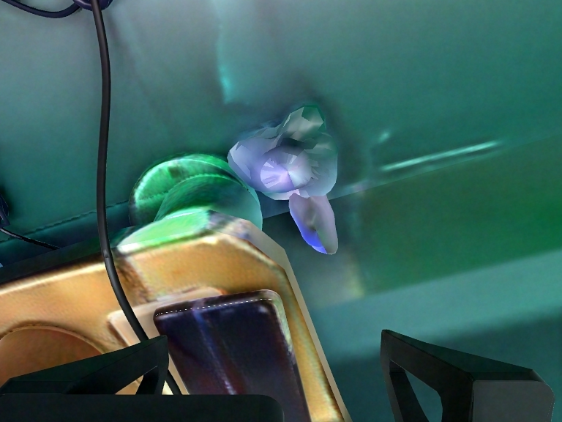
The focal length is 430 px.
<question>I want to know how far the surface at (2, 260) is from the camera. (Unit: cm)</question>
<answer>Depth: 31.1 cm.</answer>
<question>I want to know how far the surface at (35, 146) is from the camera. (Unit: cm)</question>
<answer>Depth: 26.3 cm.</answer>
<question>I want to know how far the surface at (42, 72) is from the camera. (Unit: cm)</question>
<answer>Depth: 24.0 cm.</answer>
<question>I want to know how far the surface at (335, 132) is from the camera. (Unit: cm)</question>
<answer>Depth: 25.8 cm.</answer>
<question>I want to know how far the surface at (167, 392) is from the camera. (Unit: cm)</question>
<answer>Depth: 27.2 cm.</answer>
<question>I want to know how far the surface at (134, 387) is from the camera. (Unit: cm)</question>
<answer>Depth: 26.9 cm.</answer>
